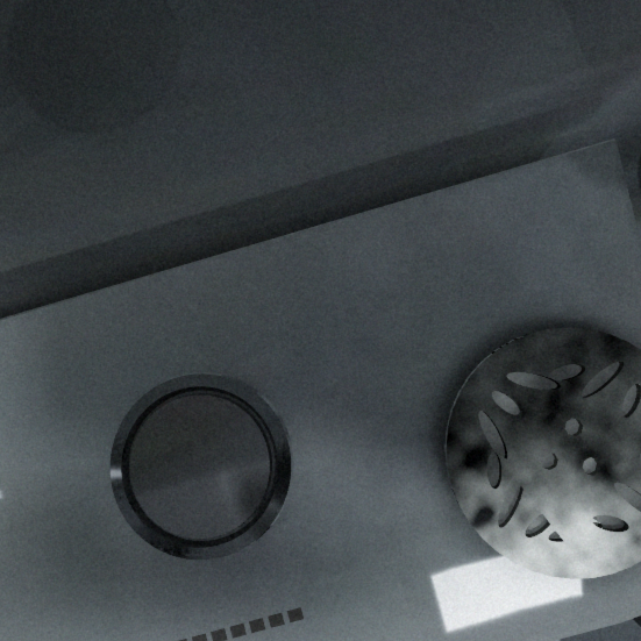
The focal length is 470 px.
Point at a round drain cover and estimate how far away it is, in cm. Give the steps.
Location: (543, 425)
Endpoints: (507, 343), (638, 562)
Apparent span = sqrt((638 - 507)^2 + (562 - 343)^2) = 255 px
Real span ≈ 8.2 cm
Depth = focal length * real span / apparent span = 470 * 8.2 / 255 = 15.1 cm
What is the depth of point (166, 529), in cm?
16.4
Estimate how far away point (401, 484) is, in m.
0.164
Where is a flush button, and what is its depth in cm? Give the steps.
Location: (223, 471)
Endpoints: (201, 393), (201, 538)
Apparent span = 538 - 393 = 145 px
Real span ≈ 5.0 cm
Depth = focal length * real span / apparent span = 470 * 5.0 / 145 = 16.2 cm
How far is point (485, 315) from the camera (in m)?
0.166
